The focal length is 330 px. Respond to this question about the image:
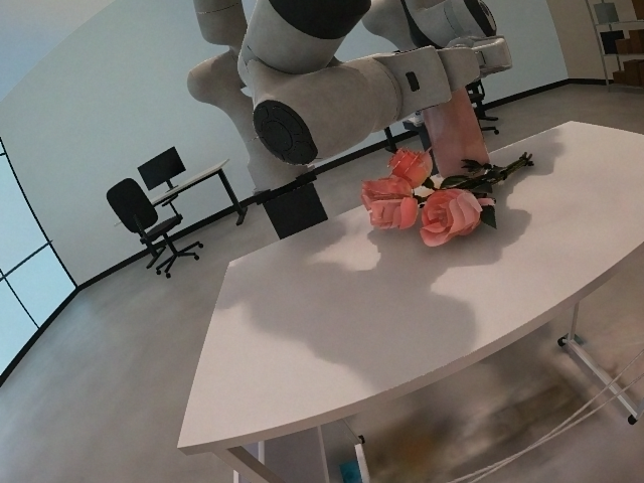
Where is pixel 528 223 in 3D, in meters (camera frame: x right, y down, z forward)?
(0.238, -0.020, 0.325)

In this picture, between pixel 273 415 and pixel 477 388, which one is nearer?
pixel 273 415

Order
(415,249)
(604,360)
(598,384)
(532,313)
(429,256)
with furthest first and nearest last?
(604,360) → (598,384) → (415,249) → (429,256) → (532,313)

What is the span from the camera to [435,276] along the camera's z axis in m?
0.32

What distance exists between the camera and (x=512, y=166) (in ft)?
1.43

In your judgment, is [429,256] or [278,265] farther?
[278,265]

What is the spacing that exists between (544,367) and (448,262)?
872 millimetres

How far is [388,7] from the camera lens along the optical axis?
2.253ft

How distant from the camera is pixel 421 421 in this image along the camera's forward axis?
90.0cm

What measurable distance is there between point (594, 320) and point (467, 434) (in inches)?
24.65

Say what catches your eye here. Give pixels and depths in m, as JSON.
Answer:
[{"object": "rose", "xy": [460, 203], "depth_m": 0.320}]

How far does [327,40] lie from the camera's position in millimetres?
257

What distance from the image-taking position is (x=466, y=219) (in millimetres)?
324

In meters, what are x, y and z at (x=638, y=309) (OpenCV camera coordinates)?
(1.157, 0.248, 0.777)

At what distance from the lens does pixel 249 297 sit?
0.44 metres

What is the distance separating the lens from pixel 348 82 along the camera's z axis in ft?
0.91

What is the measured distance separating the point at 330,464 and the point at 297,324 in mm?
820

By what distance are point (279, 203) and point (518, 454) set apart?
768 mm
